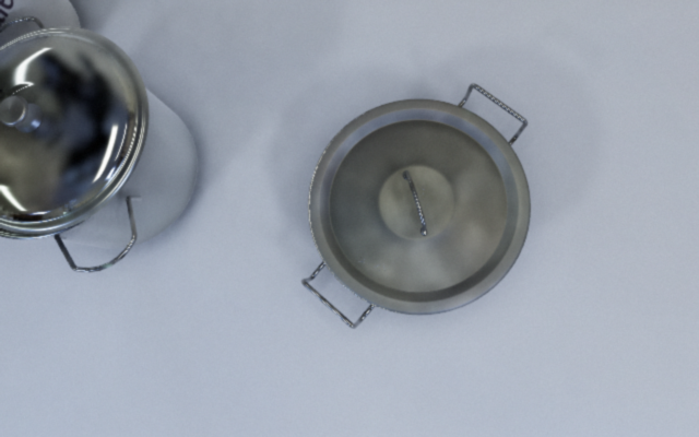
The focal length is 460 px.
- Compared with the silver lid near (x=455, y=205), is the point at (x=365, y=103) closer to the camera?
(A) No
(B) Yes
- (A)
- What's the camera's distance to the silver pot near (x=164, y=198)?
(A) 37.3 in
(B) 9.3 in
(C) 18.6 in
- (B)
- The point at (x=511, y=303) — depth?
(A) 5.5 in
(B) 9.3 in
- (B)
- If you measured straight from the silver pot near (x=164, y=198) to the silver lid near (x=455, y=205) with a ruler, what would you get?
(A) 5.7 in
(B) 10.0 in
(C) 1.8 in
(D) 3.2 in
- (A)
